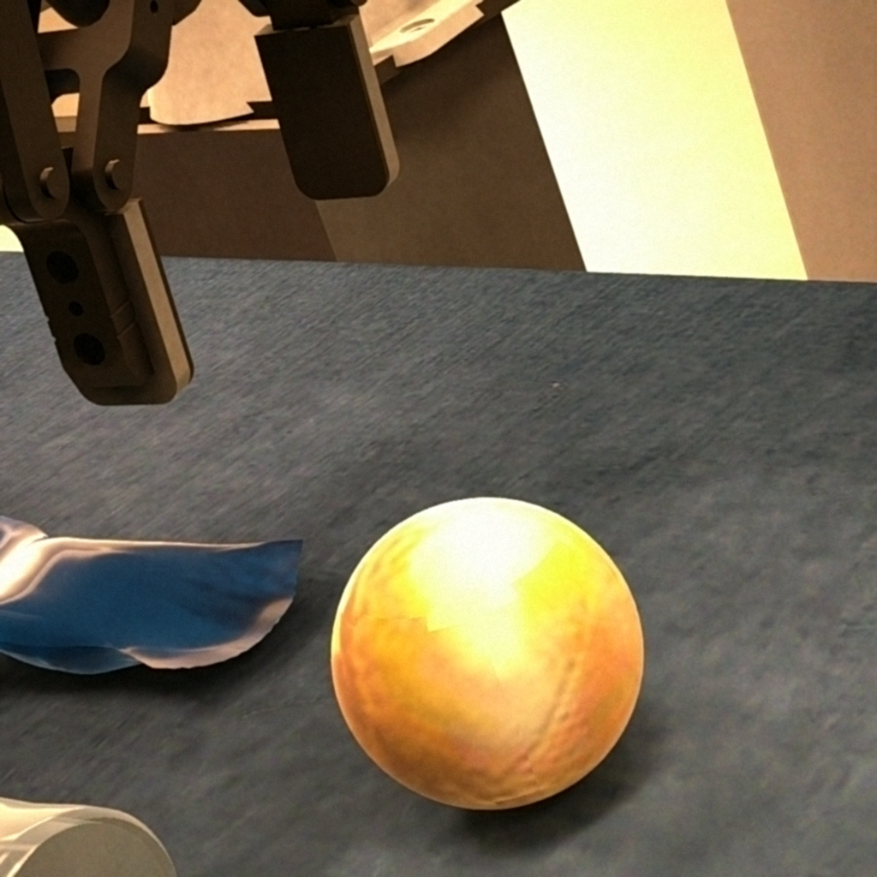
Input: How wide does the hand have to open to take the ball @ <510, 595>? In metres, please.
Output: approximately 0.063 m
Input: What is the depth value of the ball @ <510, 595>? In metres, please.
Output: approximately 0.494 m
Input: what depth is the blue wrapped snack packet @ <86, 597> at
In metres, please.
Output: approximately 0.645 m
